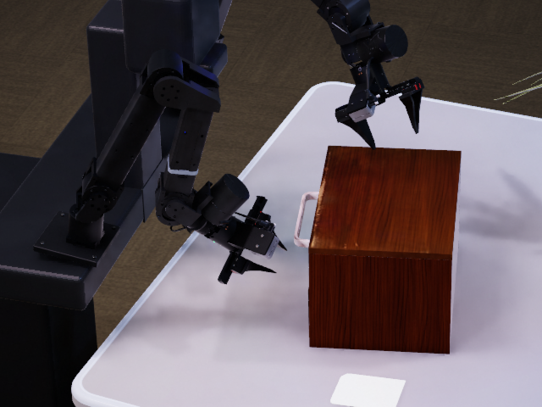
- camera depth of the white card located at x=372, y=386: 3.68 m
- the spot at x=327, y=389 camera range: 3.68 m
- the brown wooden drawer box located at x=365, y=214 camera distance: 3.76 m
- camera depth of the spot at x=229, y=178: 3.71 m
